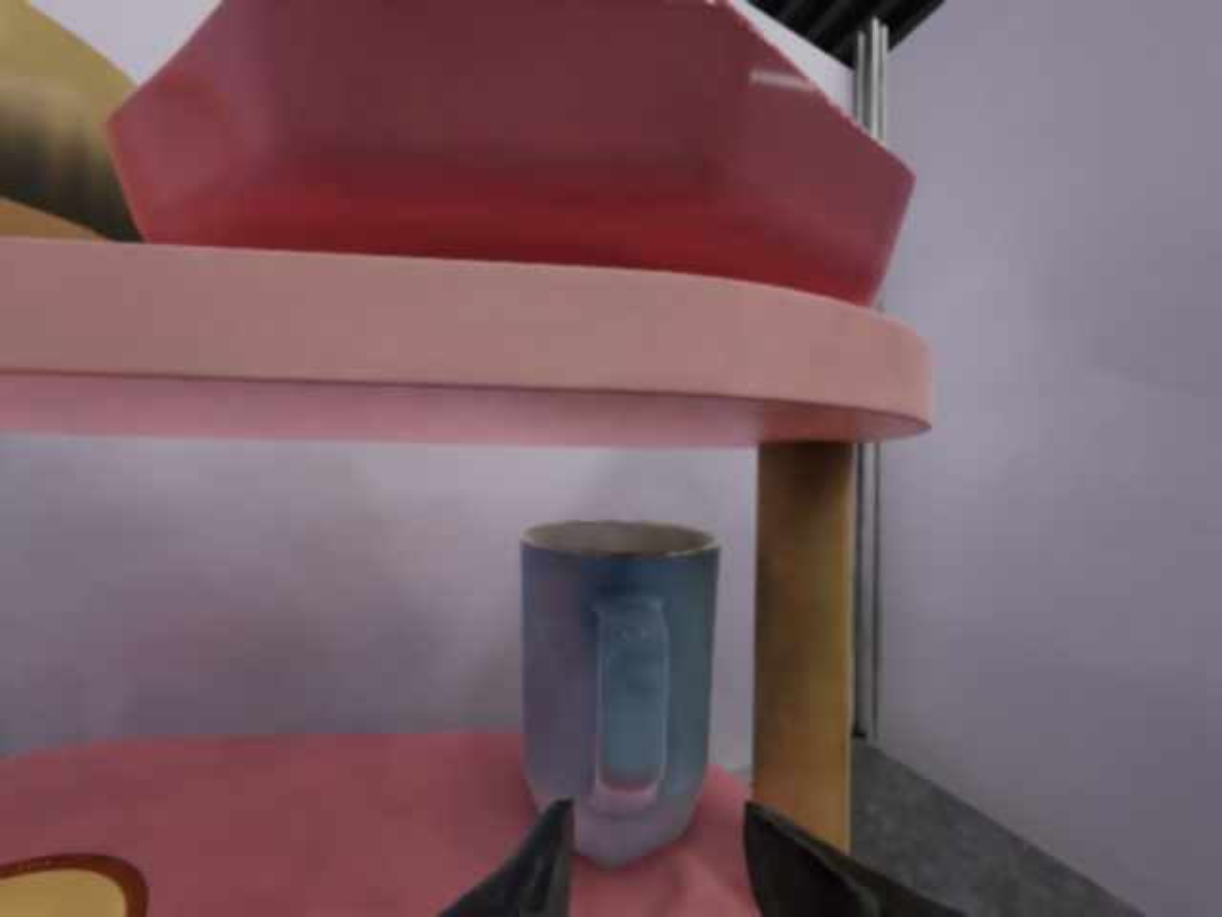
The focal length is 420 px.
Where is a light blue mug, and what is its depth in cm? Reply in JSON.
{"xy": [646, 661], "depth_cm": 10.3}
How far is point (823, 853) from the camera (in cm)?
6.7
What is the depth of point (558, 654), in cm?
14.6
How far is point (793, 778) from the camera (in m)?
0.128
